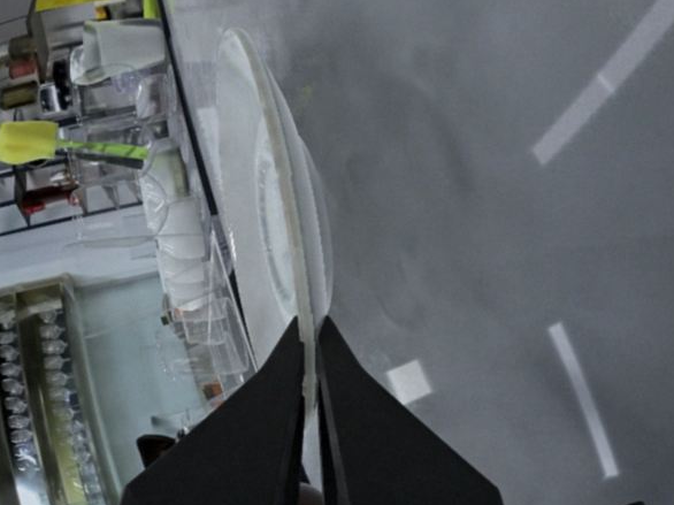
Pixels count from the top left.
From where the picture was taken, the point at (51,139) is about 39.2 cm away.
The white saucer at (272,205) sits 17.2 cm from the camera.
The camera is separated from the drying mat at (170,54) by 48.4 cm.
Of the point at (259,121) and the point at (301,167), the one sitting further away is the point at (259,121).
